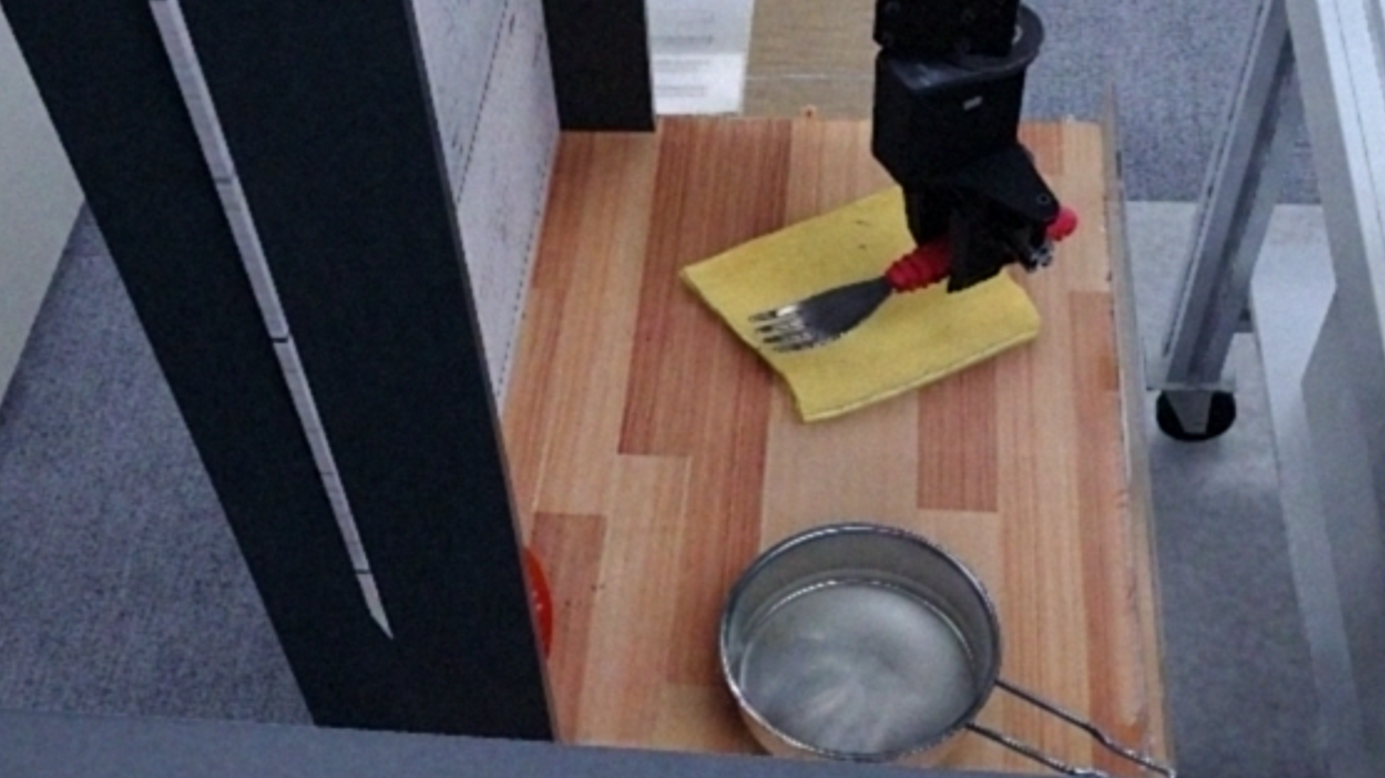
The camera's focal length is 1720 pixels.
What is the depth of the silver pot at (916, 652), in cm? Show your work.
True size: about 7.3 cm
Edge pixels: (945, 755), (958, 557)
Size in pixels = sqrt((958 - 945)^2 + (755 - 557)^2) = 198 px
Distance = focal length * true size / size in pixels = 1720 * 7.3 / 198 = 63.4 cm
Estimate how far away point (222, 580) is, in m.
1.38
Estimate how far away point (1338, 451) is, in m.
1.06
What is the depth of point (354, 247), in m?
0.42
